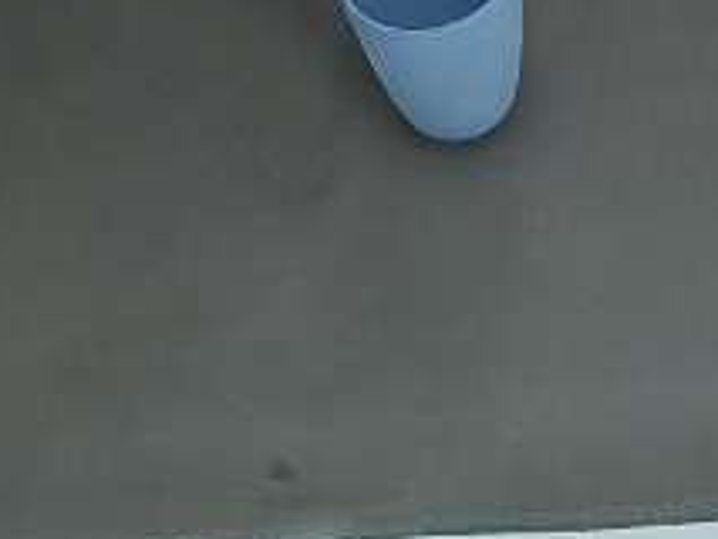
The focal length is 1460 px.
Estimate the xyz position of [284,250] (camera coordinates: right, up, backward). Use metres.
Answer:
(-0.035, 0.009, -0.691)

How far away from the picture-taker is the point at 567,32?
717 millimetres

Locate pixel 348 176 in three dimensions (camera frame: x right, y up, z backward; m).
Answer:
(-0.005, 0.045, -0.703)

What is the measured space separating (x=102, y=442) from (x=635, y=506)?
0.236 m

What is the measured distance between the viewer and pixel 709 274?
64.6cm

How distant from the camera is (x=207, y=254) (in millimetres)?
698

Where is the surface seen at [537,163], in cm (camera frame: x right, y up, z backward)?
(8.3, 5.0, -68.7)

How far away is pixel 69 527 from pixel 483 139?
26.2 centimetres

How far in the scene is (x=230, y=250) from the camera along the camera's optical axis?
69.7cm

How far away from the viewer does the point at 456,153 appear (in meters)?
0.698

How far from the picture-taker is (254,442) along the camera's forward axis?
2.132 ft

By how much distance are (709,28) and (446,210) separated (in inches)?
6.12

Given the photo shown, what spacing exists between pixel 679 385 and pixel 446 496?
10.9 centimetres

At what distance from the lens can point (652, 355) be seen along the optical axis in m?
0.634

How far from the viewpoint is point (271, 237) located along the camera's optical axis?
2.283 feet

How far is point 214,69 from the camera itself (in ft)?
2.453
